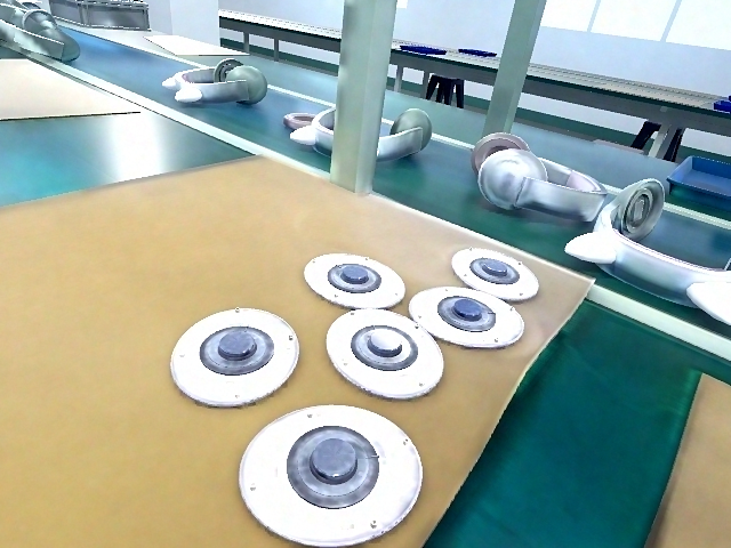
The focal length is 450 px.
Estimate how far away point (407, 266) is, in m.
0.450
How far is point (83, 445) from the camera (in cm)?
24.1
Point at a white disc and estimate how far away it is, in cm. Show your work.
Position in the image: (330, 454)
Edges: (239, 476), (422, 476)
Span in the image = 422 − 239 = 183 px
True span ≈ 9.7 cm
Distance from the camera = focal length × true span / span in the image = 450 × 9.7 / 183 = 23.9 cm
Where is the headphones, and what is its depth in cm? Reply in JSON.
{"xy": [631, 204], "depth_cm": 57.5}
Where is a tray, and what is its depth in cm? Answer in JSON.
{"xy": [693, 178], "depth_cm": 93.2}
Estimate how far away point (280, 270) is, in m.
0.416
